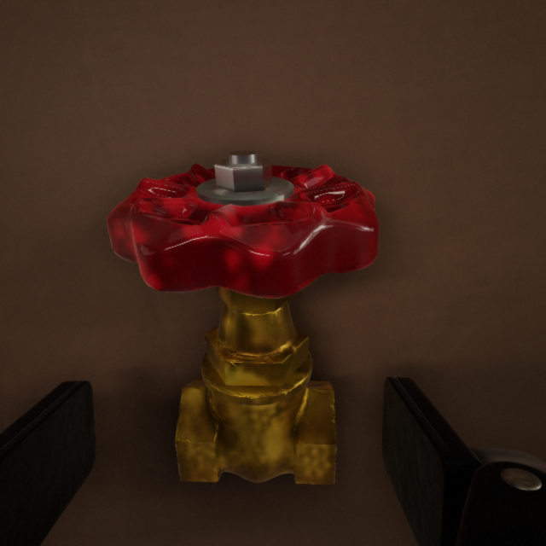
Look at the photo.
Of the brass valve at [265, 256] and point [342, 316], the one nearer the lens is the brass valve at [265, 256].
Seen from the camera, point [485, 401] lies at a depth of 13 centimeters.
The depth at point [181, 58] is 11 centimeters.
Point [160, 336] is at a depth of 13 centimeters.
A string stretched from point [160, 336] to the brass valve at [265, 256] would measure 7 centimeters.
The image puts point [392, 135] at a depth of 12 centimeters.
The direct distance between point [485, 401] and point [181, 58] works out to 12 centimeters.
